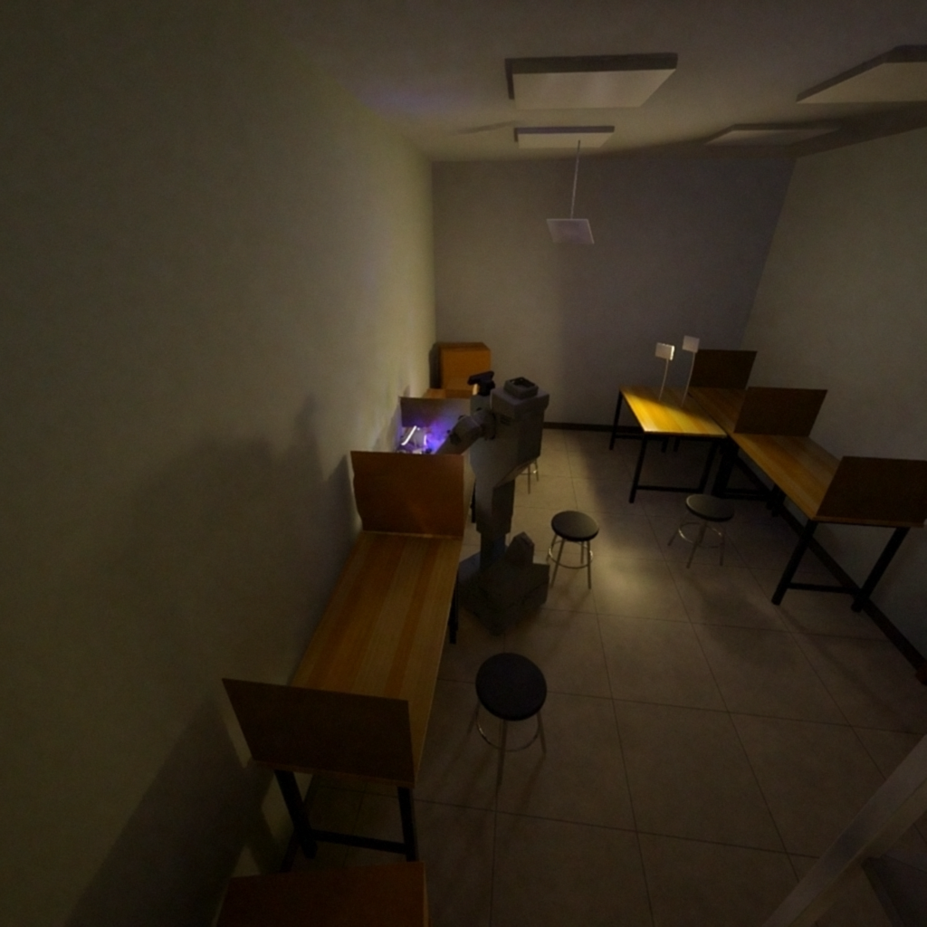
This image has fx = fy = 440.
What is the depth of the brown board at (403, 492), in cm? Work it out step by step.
True size ≈ 58.2 cm
Edges: (354, 491), (463, 495)
Apparent size = √((463 − 354)² + (495 − 491)²) = 109 px
Depth = focal length × true size ÷ apparent size = 440 × 58.2 ÷ 109 = 234.9 cm
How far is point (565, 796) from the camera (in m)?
1.991
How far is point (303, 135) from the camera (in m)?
1.624
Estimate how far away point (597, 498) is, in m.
4.153
